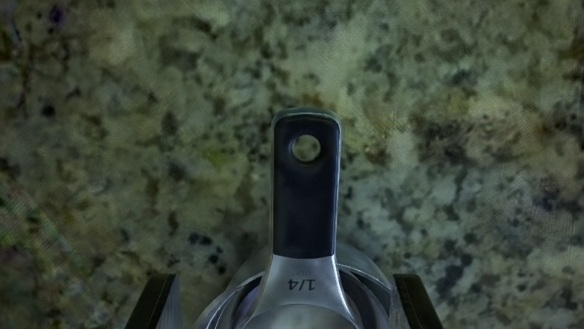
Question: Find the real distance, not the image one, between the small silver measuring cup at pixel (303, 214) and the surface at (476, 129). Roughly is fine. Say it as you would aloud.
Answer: nine centimetres

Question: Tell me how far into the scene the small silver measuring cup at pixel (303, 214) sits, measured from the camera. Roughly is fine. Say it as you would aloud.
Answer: twenty centimetres

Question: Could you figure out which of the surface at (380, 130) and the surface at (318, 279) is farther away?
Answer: the surface at (380, 130)

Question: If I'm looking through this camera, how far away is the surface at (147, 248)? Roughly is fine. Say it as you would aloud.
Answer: twenty-six centimetres

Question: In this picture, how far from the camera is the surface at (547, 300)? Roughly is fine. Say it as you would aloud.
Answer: twenty-six centimetres

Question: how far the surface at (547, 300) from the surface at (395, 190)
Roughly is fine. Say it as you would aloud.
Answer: eight centimetres

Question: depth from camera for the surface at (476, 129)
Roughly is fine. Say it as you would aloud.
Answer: twenty-five centimetres

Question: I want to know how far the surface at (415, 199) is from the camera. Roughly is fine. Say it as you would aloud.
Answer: twenty-six centimetres

